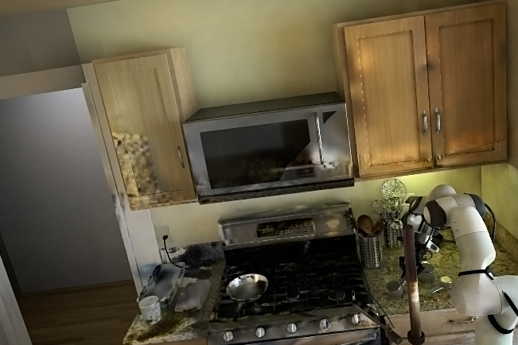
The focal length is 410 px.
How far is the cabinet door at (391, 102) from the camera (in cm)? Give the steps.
True size ≈ 72.3 cm
Edges: (383, 21), (399, 173)
Apparent size = √((399 - 383)² + (173 - 21)²) = 153 px
Depth = focal length · true size / apparent size = 410 · 72.3 / 153 = 193.7 cm
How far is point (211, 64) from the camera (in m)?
2.20
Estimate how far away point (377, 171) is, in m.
2.00
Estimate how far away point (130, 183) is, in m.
2.02
